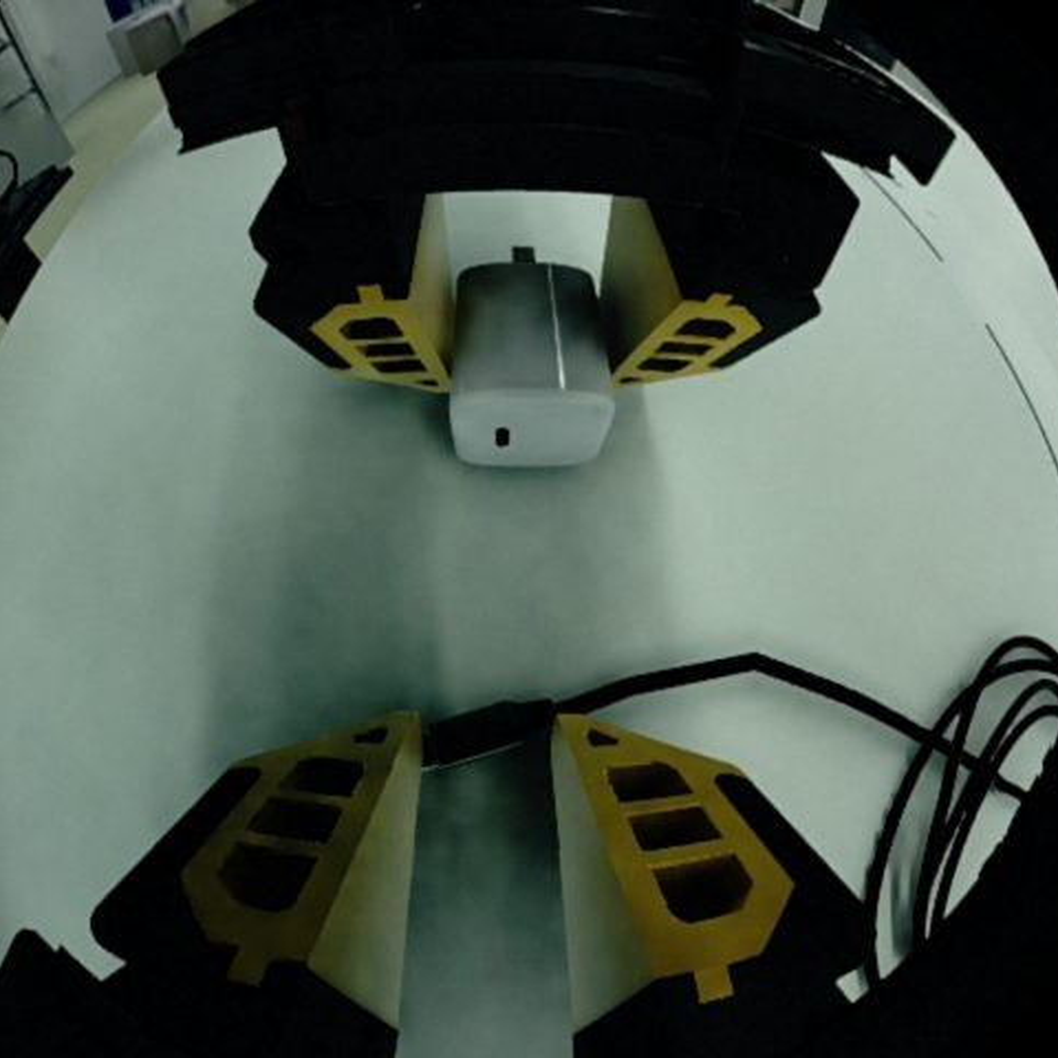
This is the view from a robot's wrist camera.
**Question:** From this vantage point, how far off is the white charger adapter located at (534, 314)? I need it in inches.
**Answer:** That's 4.1 inches.

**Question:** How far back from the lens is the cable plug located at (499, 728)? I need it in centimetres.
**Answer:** Close to 10.0 centimetres.

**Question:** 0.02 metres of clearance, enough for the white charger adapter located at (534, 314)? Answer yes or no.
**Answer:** No

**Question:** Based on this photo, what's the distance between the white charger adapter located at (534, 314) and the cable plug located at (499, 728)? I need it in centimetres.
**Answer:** The distance is about 9.1 centimetres.

